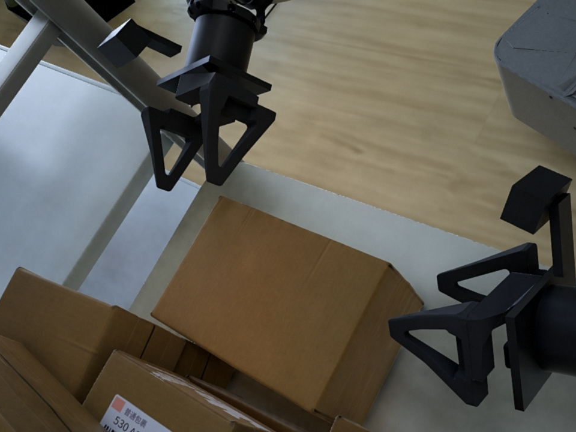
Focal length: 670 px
- Please report the distance between the lens and the spot at <39, 149>. Answer in meters. Round it.
- 0.86 meters
- What distance separates the spot at <289, 195> from the spot at <39, 149> (meters)? Round it.
- 0.36 meters
- At what distance from the camera does the spot at <249, 305> appear (meters)? Round it.
- 0.57 meters
